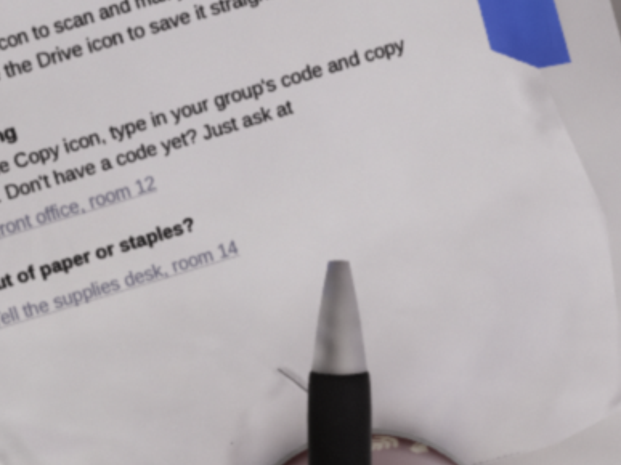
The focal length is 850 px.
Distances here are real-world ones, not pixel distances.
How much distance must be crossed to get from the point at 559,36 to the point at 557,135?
3.1cm

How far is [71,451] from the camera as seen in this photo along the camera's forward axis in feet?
0.860

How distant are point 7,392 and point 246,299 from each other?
8.1cm

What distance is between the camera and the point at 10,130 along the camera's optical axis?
0.862 ft

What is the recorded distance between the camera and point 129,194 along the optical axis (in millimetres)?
265

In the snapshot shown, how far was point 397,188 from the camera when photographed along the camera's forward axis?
26.9 cm

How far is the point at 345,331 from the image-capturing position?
136mm

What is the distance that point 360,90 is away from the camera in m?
0.267

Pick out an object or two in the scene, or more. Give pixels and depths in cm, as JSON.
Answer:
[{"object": "pen", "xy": [337, 331], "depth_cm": 13.6}]

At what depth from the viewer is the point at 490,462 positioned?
273 mm

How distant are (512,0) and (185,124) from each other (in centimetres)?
10.9

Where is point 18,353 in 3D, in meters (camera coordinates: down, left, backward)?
(0.038, 0.092, -0.265)

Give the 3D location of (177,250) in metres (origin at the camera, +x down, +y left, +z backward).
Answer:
(0.006, 0.042, -0.267)

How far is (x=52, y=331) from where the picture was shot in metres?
0.266
